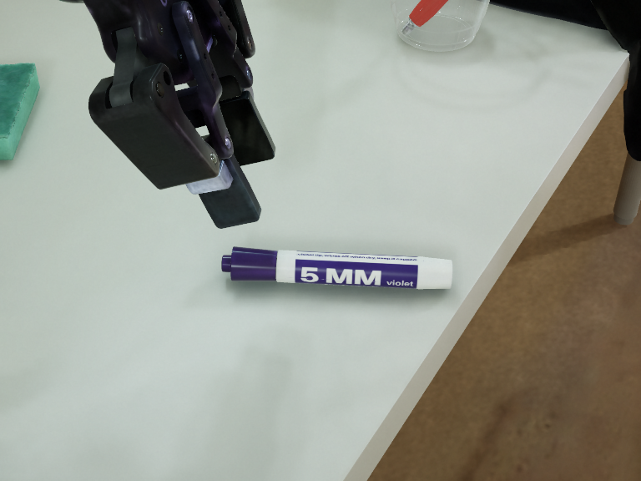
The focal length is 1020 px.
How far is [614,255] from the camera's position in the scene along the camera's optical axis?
1704 millimetres

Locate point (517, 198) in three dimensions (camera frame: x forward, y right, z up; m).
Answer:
(0.600, 0.116, 0.025)

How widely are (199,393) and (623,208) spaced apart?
4.534 ft

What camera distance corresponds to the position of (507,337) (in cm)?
156.2

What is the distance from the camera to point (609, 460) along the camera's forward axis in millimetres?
1391

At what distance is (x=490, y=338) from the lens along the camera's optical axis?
5.121 feet

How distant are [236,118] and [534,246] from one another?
129.4cm

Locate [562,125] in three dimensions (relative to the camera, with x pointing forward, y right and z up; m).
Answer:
(0.657, 0.156, 0.074)

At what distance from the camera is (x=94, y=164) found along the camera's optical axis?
2.043ft

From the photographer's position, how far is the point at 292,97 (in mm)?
680

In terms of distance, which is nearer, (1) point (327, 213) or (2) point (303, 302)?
(2) point (303, 302)

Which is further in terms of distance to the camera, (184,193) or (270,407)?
(184,193)

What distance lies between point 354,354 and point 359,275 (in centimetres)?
4.6

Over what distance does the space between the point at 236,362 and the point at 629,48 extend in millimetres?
396

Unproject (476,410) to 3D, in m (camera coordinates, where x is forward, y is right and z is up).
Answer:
(1.456, 0.222, -0.242)

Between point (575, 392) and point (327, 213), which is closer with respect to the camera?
point (327, 213)

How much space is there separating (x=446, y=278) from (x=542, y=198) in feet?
0.413

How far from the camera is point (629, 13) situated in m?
0.736

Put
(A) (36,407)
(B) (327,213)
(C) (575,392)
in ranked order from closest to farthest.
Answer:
(A) (36,407) → (B) (327,213) → (C) (575,392)

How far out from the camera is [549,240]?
173.2 cm

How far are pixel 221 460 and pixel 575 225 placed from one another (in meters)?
1.396

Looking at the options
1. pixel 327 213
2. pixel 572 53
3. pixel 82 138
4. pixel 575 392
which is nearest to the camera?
pixel 327 213

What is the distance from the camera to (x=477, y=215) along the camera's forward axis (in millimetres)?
589
